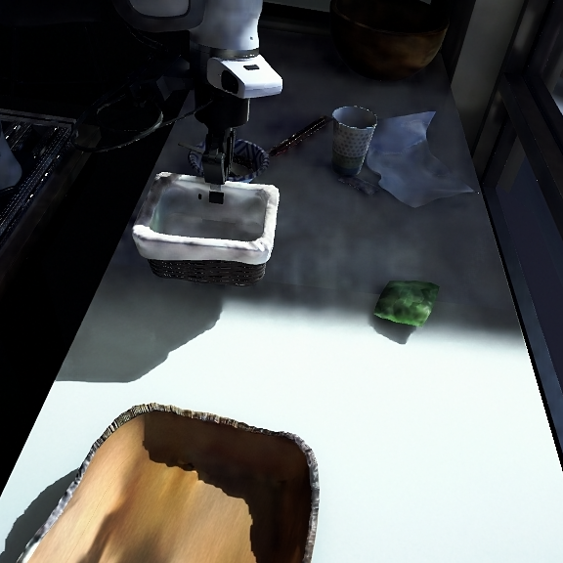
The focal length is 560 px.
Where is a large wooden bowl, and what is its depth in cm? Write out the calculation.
Position in the image: (402, 44)
Endpoints: (332, 40), (442, 40)
Size in pixels = 442 − 332 = 110 px
Physical size ≈ 27.3 cm
Depth = focal length × physical size ÷ size in pixels = 560 × 27.3 ÷ 110 = 139.0 cm
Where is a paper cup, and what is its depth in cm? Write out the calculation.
Position in the image: (362, 119)
Endpoints: (354, 174), (355, 106)
Size in pixels = √((355 − 354)² + (174 − 106)²) = 68 px
Physical size ≈ 13.2 cm
Depth = focal length × physical size ÷ size in pixels = 560 × 13.2 ÷ 68 = 108.7 cm
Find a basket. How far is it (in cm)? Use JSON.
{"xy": [186, 235], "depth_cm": 83.7}
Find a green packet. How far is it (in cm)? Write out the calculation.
Position in the image: (420, 302)
Endpoints: (381, 293), (432, 307)
Size in pixels = √((432 − 381)² + (307 − 293)²) = 53 px
Physical size ≈ 8.4 cm
Depth = focal length × physical size ÷ size in pixels = 560 × 8.4 ÷ 53 = 88.8 cm
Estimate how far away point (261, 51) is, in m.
1.521
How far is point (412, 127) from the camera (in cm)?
117.0
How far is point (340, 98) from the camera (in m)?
1.376
